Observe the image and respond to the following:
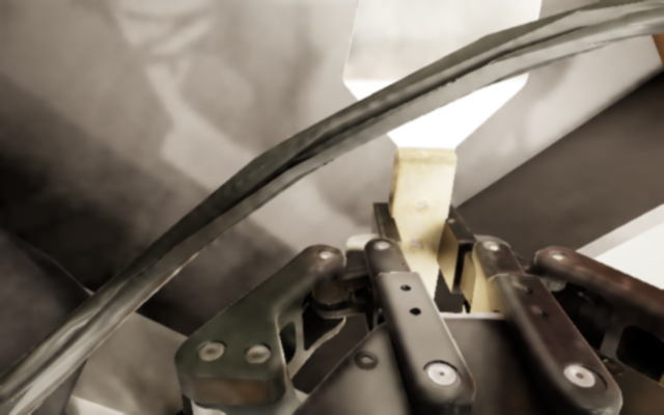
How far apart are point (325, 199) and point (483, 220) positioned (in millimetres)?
101

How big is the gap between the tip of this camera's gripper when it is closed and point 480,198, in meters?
0.11

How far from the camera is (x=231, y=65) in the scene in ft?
0.67

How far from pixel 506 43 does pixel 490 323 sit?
62 mm

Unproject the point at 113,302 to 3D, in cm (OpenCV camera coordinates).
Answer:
(-4.3, 1.9, 7.7)

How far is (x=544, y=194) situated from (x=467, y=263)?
0.402ft

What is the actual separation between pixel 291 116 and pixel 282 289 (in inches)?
5.59

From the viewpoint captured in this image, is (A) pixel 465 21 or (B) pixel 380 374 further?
(A) pixel 465 21

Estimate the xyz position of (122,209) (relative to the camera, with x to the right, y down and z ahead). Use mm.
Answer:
(-137, 1, 257)

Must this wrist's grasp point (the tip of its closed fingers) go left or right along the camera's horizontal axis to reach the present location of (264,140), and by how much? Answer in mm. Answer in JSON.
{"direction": "left", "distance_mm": 74}

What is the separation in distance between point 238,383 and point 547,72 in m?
0.22

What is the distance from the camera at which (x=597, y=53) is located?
0.687 ft

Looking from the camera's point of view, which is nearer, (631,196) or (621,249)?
(631,196)

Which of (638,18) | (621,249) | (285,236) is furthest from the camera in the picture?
(621,249)

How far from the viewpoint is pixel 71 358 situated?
0.247 ft

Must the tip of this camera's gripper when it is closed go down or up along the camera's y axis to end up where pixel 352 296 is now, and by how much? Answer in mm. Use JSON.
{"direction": "down", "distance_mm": 20}

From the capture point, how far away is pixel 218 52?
20.1 cm

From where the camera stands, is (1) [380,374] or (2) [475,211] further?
(2) [475,211]

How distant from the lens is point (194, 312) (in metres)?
0.32

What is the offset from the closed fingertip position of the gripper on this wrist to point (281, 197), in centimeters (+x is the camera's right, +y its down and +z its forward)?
(-6.7, -1.5, 8.6)

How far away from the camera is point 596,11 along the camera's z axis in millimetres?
64

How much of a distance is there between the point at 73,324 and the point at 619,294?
0.13 metres

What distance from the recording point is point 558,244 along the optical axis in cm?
20.0

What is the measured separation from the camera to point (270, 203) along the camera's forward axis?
26.0 cm

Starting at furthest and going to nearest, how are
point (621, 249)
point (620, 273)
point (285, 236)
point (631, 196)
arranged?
1. point (621, 249)
2. point (285, 236)
3. point (631, 196)
4. point (620, 273)

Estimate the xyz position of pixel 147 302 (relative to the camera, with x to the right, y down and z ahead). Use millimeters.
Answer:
(-147, 76, 314)

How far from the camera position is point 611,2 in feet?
0.21
